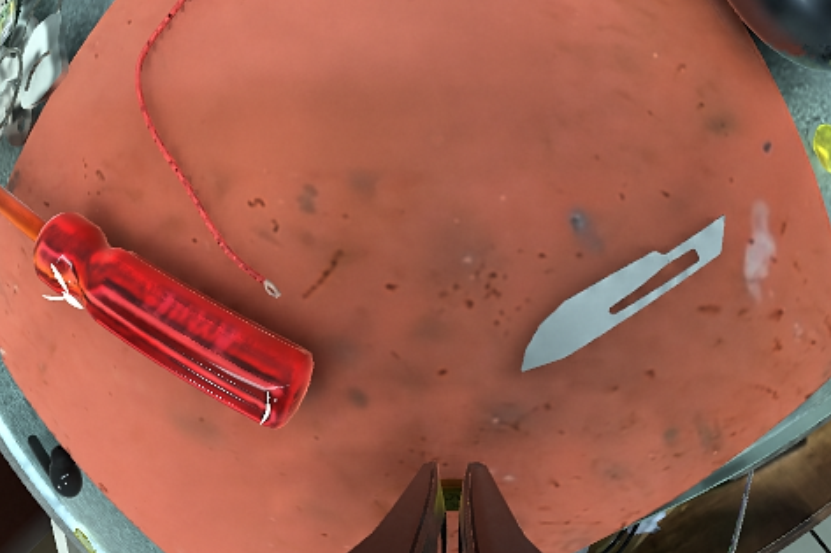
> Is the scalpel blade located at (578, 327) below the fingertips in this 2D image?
no
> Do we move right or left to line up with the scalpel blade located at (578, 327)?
right
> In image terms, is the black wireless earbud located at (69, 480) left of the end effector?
yes
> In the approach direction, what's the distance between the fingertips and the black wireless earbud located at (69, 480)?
0.8 cm
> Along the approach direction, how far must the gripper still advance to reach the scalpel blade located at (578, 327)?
1.2 cm
